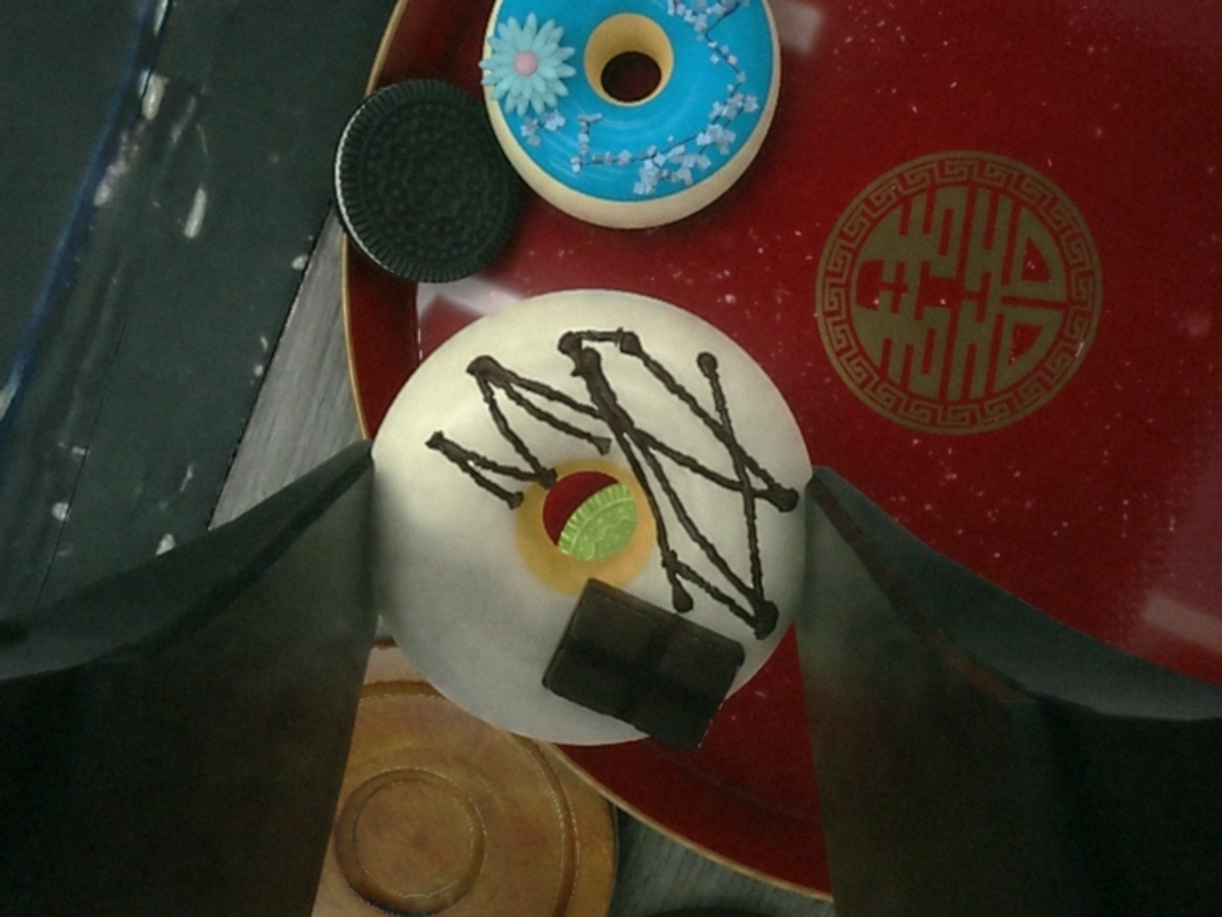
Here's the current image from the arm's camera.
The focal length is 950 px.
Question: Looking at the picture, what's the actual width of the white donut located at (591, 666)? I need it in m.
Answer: 0.061 m

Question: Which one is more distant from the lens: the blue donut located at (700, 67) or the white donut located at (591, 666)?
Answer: The blue donut

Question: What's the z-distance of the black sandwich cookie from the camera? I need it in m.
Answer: 0.224 m

